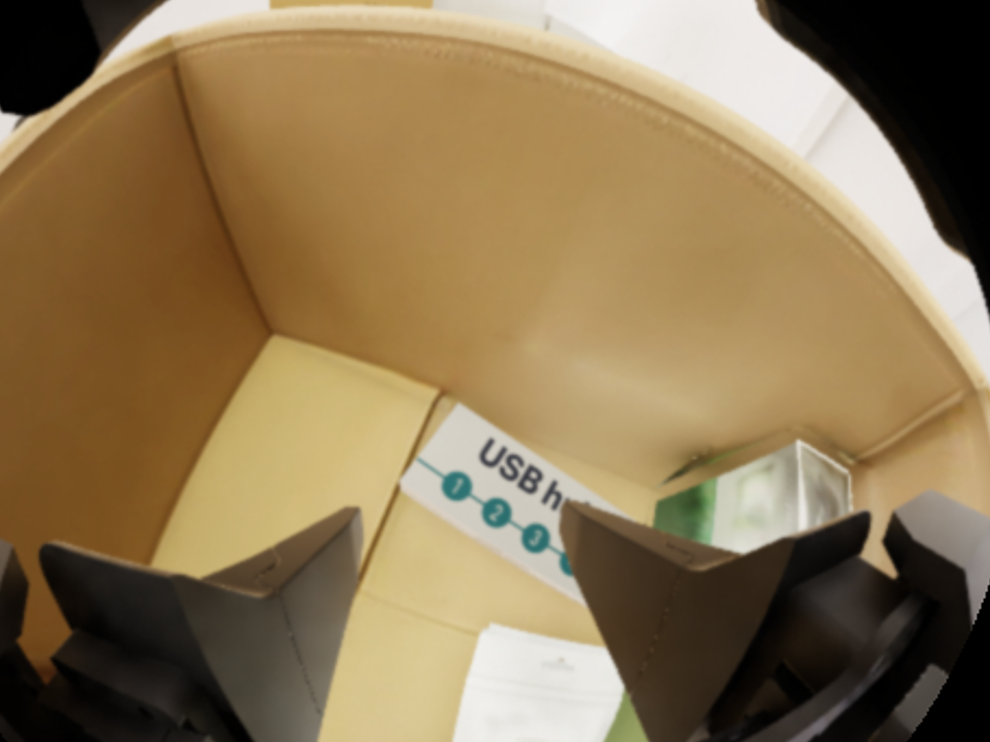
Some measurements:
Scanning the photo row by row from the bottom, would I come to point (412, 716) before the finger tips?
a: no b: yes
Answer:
b
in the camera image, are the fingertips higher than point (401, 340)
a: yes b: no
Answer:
b
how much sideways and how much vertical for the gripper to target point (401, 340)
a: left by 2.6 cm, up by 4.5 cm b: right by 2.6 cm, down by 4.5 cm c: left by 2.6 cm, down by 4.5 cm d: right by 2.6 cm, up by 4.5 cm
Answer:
a
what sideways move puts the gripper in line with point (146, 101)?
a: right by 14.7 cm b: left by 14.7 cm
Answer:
b
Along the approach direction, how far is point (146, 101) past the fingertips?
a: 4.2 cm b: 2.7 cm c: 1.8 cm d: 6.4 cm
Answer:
a
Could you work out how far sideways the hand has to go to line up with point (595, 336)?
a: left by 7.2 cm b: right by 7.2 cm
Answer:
b
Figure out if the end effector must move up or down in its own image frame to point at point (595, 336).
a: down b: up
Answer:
b
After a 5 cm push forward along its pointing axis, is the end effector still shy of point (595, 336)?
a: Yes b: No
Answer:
a
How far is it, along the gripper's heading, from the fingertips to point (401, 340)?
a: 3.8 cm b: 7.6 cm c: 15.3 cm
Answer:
c
